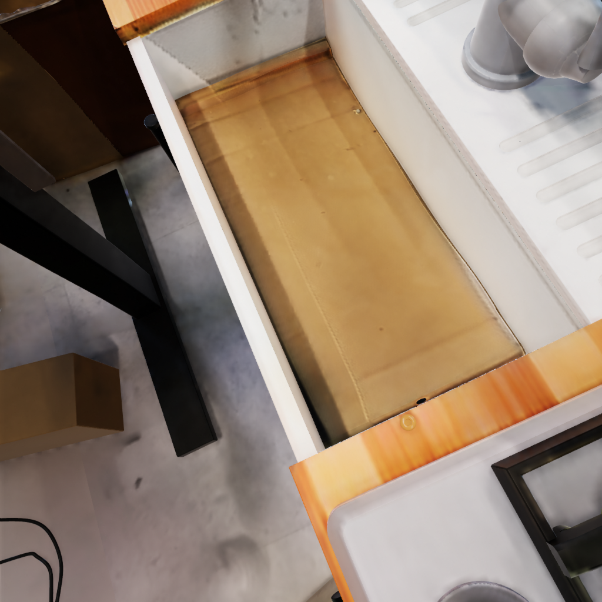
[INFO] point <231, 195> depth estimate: 0.372 metres.
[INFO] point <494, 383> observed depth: 0.219 metres.
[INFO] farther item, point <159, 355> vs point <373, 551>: Point <159, 355>.
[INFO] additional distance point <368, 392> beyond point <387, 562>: 0.117 metres.
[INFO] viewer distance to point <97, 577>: 0.737 metres.
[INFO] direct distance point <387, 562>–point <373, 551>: 0.007 metres.
